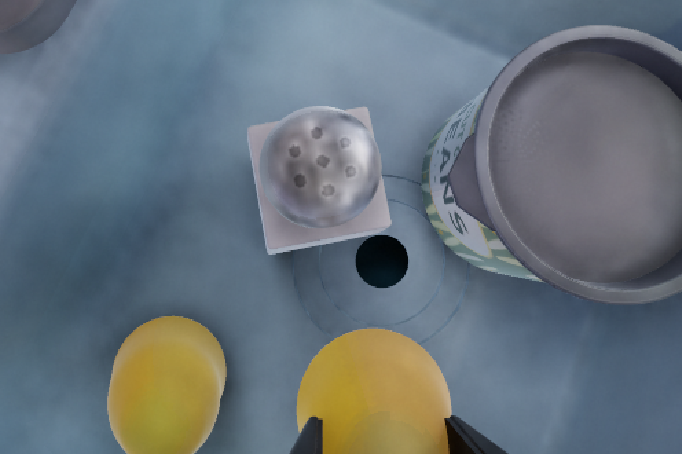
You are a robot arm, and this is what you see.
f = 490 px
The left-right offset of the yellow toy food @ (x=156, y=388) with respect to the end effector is 5.2 cm to the left.
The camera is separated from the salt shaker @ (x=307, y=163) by 8.9 cm.
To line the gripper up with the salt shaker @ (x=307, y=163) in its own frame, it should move 1.5 cm to the left and 5.7 cm up.
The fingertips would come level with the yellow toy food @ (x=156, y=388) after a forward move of 1.2 cm.
